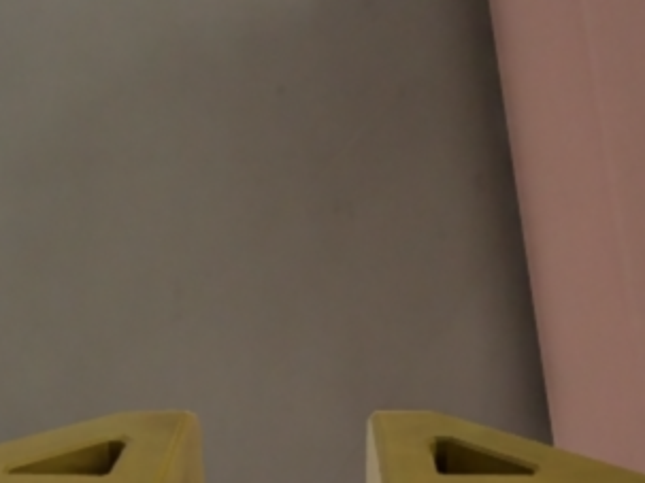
**Give the depth of the surface at 301,190 relative to the camera. Answer in metres. No need to be exact.**
0.22 meters

**Is the separation between the surface at 250,79 and the camera under 0.36 meters?**
yes

**the depth at the surface at 471,252, in metres? No need to be exact.**
0.22 meters

**The surface at 135,201 is how far from the camera, in metres? No need to be exact.**
0.22 meters

**What's the depth to the surface at 599,181, in metres? No need to be exact.**
0.18 meters

